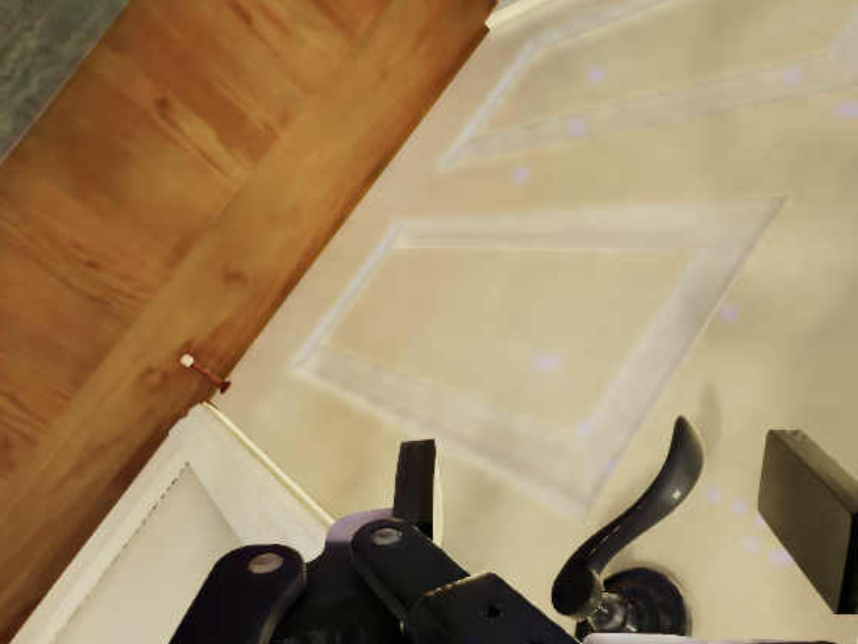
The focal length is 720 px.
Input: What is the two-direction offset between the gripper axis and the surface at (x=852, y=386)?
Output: Right 17 centimeters and down 5 centimeters
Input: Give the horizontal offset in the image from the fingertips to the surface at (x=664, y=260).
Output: Right 12 centimeters
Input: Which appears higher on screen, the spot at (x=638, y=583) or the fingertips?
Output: The fingertips
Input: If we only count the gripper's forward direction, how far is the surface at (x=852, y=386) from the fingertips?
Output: About 19 centimeters
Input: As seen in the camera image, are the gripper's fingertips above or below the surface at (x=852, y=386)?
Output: Below
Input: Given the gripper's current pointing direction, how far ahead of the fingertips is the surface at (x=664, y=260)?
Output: About 37 centimeters
